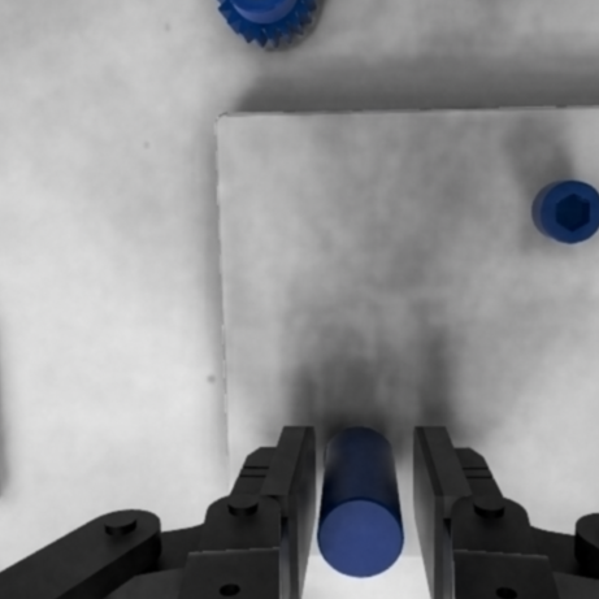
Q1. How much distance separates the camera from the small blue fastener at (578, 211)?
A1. About 14.0 centimeters.

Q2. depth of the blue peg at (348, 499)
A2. It's about 12.8 centimeters away.

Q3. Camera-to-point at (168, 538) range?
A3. That's 11.6 centimeters.

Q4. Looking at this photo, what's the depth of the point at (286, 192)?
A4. Estimated at 15.4 centimeters.

